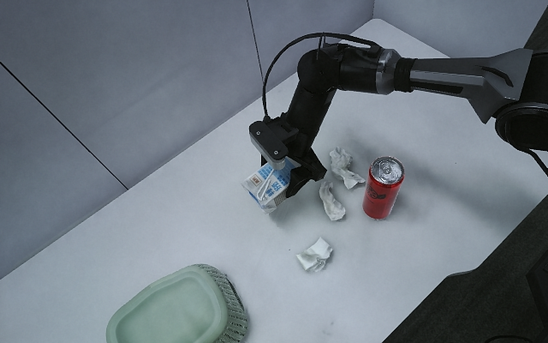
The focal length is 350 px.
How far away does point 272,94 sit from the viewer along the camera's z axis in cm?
88.9

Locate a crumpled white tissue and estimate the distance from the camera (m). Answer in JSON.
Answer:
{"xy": [342, 161], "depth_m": 0.732}

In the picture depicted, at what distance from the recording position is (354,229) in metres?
0.684

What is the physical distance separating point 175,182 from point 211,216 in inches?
5.06

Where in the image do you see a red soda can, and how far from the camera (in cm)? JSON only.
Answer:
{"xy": [386, 192], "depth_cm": 58.4}

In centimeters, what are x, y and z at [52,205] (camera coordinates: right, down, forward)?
(-43.9, 6.7, 69.9)

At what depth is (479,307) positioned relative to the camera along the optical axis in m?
1.257

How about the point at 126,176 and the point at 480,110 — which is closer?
the point at 480,110

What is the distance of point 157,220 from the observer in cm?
74.9

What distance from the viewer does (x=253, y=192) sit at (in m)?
0.610

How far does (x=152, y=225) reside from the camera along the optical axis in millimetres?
745

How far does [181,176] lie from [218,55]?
0.912 ft

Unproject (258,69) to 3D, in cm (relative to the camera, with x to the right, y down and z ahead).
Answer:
(-3.7, -23.9, 82.3)

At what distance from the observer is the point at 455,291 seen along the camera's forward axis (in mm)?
1293

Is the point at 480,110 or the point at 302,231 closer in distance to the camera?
the point at 480,110

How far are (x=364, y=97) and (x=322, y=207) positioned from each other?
0.306 m

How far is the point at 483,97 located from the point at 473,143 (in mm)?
422

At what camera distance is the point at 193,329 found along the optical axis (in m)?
0.533

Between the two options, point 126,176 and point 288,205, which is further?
point 126,176
